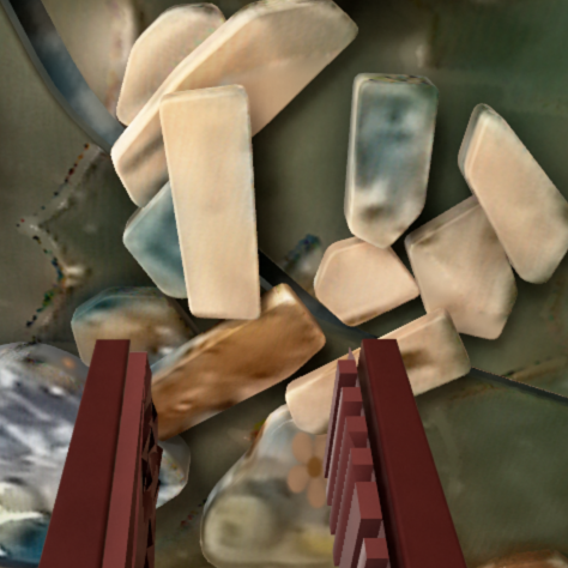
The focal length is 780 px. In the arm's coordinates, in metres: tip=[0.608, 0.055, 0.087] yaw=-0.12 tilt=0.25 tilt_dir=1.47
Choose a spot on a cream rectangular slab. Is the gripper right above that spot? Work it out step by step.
Cream rectangular slab: pixel (205, 147)
Spot straight below the gripper: (241, 275)
Error right in the image ≈ -0.006 m
Error up in the image ≈ 0.021 m
Image right, in the arm's axes = (cos(yaw), sin(yaw)) = (cos(-0.12), sin(-0.12)) = (0.993, -0.120)
Image up, in the arm's axes = (-sin(yaw), cos(yaw)) = (0.120, 0.993)
Move = error right × image right + error up × image up = -0.006 × (0.993, -0.120) + 0.021 × (0.120, 0.993) = (-0.003, 0.022) m
Goal = tip + move = (0.608, 0.055) + (-0.003, 0.022) = (0.605, 0.077) m
Distance to move = √((-0.003)² + 0.022²) = 0.022 m
Lined up (within 0.02 m)? 0.022 ≥ 0.02, so no
